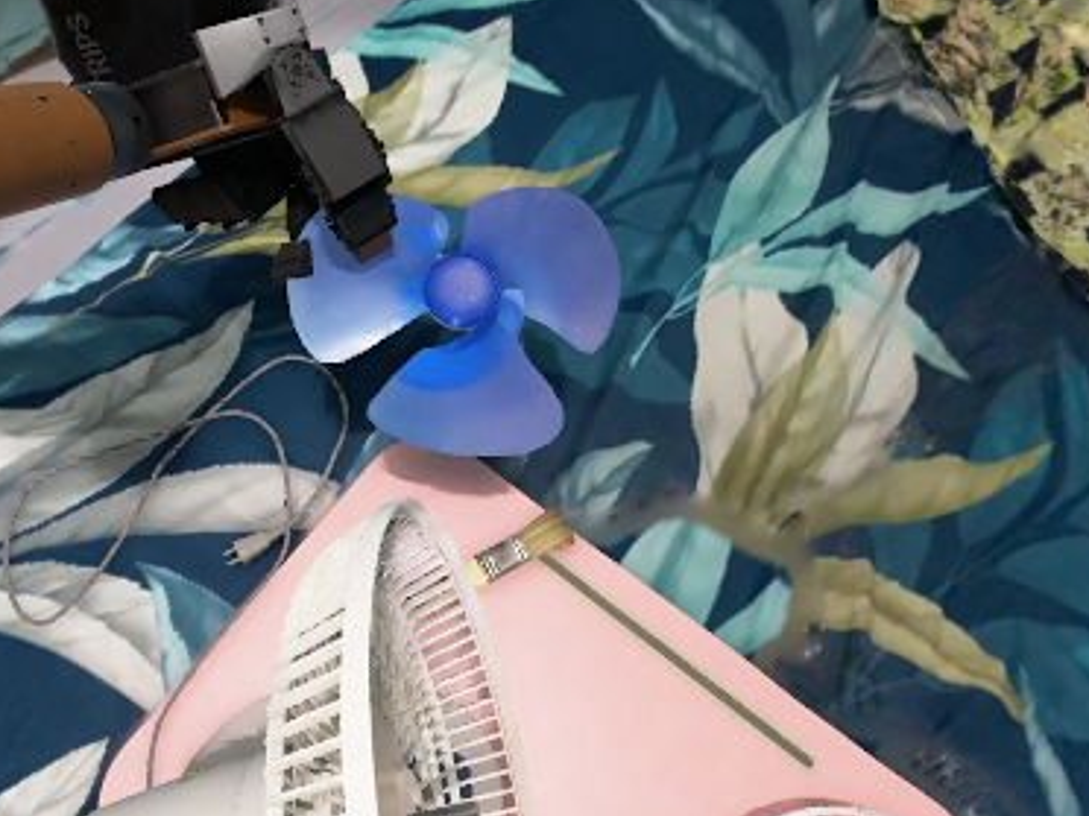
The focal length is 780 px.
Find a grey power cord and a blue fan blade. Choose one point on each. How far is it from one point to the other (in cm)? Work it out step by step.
Grey power cord: pixel (256, 542), depth ≈ 63.4 cm
Blue fan blade: pixel (496, 390), depth ≈ 50.3 cm
Gap in the image plane ≈ 23.0 cm
Depth gap = 63.4 - 50.3 = 13.1 cm
Distance = √(gap in the image plane² + depth gap²) = √(23.0² + 13.1²) = 26.5 cm
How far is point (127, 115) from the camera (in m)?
0.372
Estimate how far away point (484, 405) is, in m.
0.504
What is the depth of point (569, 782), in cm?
60.0
